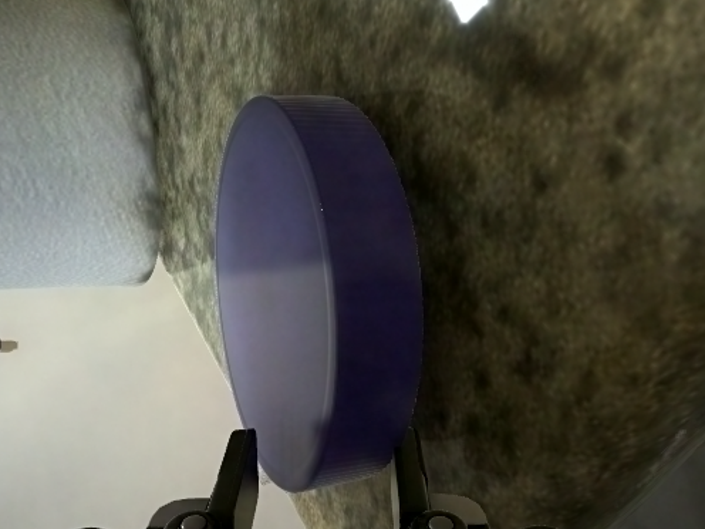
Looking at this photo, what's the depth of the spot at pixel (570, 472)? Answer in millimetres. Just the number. 150
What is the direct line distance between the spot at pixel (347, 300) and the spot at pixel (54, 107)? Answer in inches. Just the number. 9.0
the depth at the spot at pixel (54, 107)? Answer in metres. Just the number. 0.309
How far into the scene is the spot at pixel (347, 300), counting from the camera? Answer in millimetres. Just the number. 145
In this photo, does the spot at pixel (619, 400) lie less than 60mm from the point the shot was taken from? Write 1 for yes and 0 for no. 0
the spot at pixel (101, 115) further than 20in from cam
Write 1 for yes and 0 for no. 0
